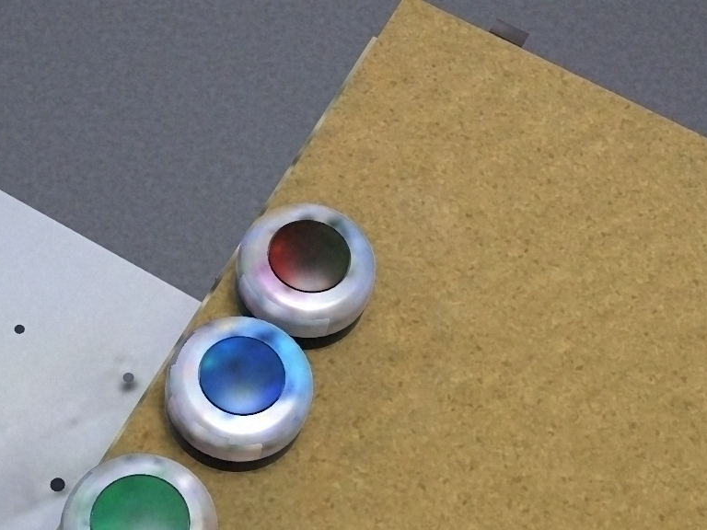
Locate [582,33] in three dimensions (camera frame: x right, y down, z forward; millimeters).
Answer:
(392, -397, 2524)

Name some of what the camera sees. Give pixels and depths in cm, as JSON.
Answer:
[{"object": "blue-topped push button", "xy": [217, 442], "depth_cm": 69.1}, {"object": "red-topped push button", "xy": [309, 325], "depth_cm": 73.3}, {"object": "blue disc", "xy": [229, 364], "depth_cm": 70.3}, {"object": "dark red disc", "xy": [320, 256], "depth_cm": 74.2}]

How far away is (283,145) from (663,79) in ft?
2.22

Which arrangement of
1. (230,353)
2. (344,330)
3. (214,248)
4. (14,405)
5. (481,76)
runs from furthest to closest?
(214,248)
(14,405)
(481,76)
(344,330)
(230,353)

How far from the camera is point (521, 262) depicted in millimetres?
809

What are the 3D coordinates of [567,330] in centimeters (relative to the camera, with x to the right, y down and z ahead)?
(11.5, 3.5, 79.2)

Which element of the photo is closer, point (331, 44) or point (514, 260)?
point (514, 260)

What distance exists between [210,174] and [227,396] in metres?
1.59

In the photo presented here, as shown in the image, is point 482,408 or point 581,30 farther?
point 581,30

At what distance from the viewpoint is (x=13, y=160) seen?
7.276ft

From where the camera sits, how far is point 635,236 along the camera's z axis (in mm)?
831

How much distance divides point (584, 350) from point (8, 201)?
63.1cm

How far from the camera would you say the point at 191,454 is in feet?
2.34

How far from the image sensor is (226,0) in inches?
95.89

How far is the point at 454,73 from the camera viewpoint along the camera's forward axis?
2.846 ft

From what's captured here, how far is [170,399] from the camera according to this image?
2.294ft

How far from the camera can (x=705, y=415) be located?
2.561 feet

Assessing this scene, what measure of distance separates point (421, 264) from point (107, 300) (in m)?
0.49
